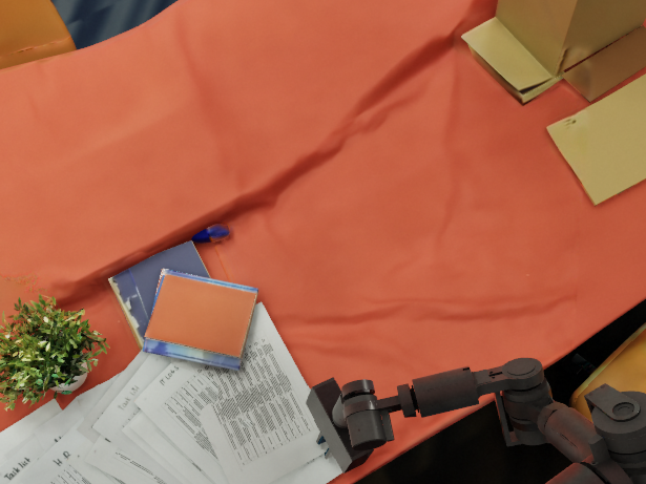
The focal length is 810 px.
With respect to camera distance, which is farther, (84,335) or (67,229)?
(67,229)

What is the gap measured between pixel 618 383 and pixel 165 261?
3.560ft

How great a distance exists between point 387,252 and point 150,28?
2.720ft

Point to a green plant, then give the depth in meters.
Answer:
(39,364), 1.443 meters

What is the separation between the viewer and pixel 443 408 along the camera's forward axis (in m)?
1.217

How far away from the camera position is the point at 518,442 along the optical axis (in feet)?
4.108

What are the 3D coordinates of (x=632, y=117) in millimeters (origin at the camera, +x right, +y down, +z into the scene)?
(724, -292, 1887)

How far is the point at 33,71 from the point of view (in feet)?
6.347

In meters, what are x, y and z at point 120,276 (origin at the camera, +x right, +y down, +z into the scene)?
(-0.421, 0.072, 1.671)

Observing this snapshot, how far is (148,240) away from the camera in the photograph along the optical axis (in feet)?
5.505

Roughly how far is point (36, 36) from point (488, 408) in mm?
1584

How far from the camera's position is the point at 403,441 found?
5.124ft

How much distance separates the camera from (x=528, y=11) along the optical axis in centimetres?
188.1

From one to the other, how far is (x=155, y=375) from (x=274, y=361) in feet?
0.775

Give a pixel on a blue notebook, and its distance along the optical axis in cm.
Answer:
[143,282], 166.5 cm

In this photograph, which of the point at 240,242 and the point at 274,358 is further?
the point at 240,242

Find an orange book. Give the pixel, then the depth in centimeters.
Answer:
[200,325], 161.3 centimeters

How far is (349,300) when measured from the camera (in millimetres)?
1687

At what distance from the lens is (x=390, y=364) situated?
163.0cm

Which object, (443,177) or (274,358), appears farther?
(443,177)

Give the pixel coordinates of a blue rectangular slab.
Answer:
(171, 352)

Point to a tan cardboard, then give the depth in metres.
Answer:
(624, 144), 1.854 metres
